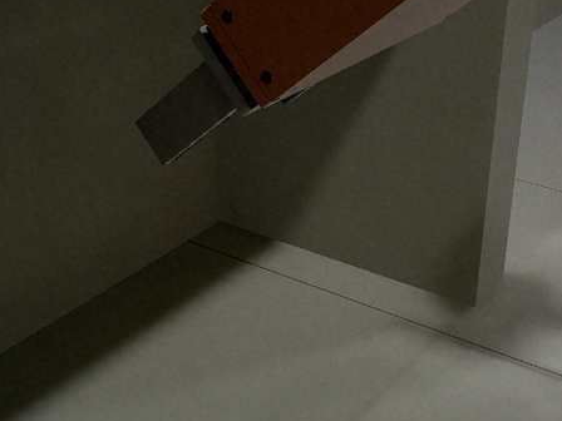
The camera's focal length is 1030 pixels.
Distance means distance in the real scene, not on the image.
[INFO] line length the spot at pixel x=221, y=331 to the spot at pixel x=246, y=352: 0.07 m
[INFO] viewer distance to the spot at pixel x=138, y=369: 1.54 m
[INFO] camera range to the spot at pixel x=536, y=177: 2.16 m
